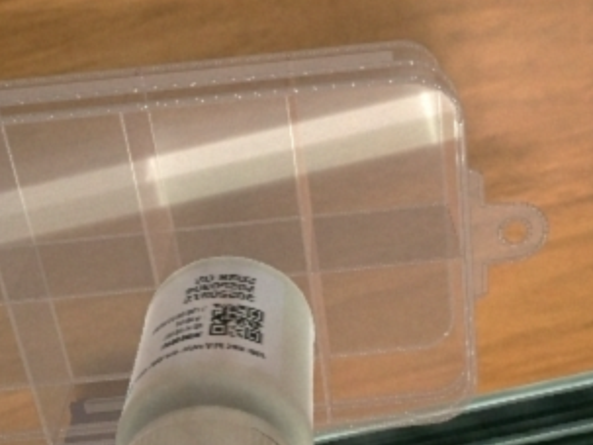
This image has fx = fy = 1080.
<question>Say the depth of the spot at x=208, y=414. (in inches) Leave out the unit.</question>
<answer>5</answer>
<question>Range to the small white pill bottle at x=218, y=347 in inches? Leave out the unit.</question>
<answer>6</answer>
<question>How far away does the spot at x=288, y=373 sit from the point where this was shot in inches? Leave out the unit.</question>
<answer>6</answer>
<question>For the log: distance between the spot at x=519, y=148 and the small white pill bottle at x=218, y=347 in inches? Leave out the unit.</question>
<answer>3</answer>
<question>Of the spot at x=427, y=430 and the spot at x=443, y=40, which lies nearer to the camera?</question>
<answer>spot at x=443, y=40</answer>
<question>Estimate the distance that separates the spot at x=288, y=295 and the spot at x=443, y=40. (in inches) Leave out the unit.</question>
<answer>2</answer>
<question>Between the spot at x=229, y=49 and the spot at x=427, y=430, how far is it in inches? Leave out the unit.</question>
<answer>4</answer>
